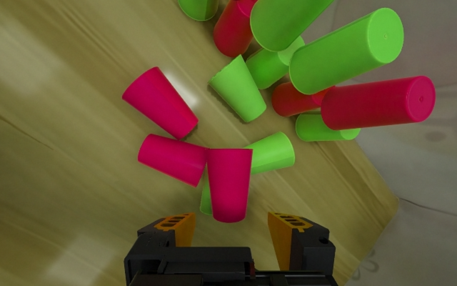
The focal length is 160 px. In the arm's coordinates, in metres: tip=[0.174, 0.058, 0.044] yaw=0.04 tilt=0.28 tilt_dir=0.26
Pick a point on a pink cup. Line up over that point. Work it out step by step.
Pink cup: pixel (226, 199)
Spot straight below the gripper: (230, 214)
Error right in the picture: about -0.004 m
Error up in the picture: about 0.018 m
Picture right, in the arm's axes = (cos(yaw), sin(yaw)) = (cos(0.04), sin(0.04)) = (0.999, 0.040)
Picture up, in the arm's axes = (-sin(yaw), cos(yaw)) = (-0.040, 0.999)
Move = error right * picture right + error up * picture up = -0.004 * (0.999, 0.040) + 0.018 * (-0.040, 0.999) = (-0.005, 0.018) m
Target = tip + move = (0.174, 0.058) + (-0.005, 0.018) = (0.169, 0.076) m
Length of the move = sqrt((-0.005)^2 + 0.018^2) = 0.019 m
Lined up already (within 0.02 m)? 0.019 < 0.02, so yes
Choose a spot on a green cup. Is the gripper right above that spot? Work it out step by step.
Green cup: pixel (248, 106)
Spot straight below the gripper: (230, 214)
Error right in the picture: about 0.042 m
Error up in the picture: about 0.128 m
Picture right, in the arm's axes = (cos(yaw), sin(yaw)) = (cos(0.04), sin(0.04)) = (0.999, 0.040)
Picture up, in the arm's axes = (-sin(yaw), cos(yaw)) = (-0.040, 0.999)
Move = error right * picture right + error up * picture up = 0.042 * (0.999, 0.040) + 0.128 * (-0.040, 0.999) = (0.037, 0.130) m
Target = tip + move = (0.174, 0.058) + (0.037, 0.130) = (0.211, 0.188) m
Length of the move = sqrt(0.037^2 + 0.130^2) = 0.135 m
Lined up (within 0.02 m)? 0.135 >= 0.02, so no
